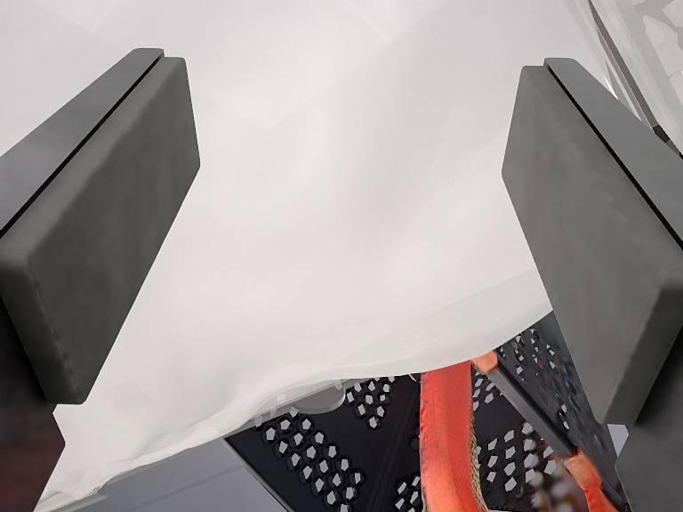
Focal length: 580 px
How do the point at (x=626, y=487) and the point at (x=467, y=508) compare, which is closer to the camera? the point at (x=626, y=487)
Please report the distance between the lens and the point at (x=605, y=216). 2.1 inches
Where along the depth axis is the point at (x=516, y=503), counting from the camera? 27.7 inches
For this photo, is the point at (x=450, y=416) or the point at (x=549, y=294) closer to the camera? the point at (x=549, y=294)
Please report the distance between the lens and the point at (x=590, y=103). 2.7 inches
